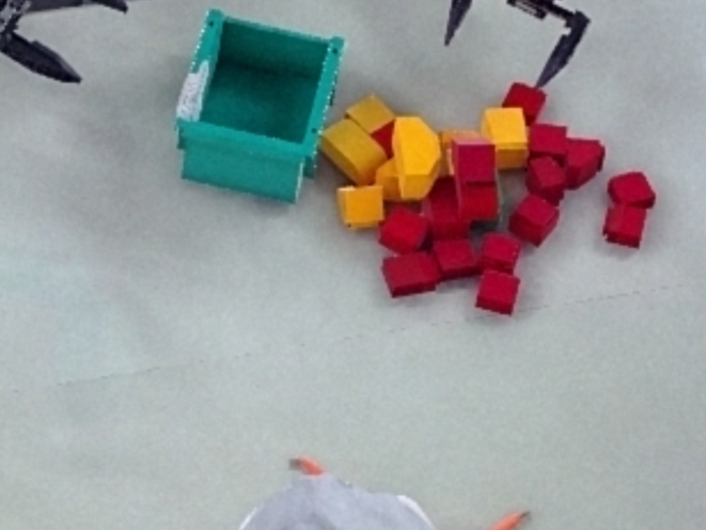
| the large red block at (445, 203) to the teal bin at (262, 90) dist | 0.7 ft. |
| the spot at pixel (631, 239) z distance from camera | 14.9 ft. |
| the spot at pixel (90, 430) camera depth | 14.3 ft. |
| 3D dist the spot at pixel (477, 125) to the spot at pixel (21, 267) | 1.4 ft. |
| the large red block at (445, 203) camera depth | 14.8 ft. |
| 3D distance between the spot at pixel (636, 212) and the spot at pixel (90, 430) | 1.7 ft. |
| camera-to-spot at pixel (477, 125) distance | 15.1 ft. |
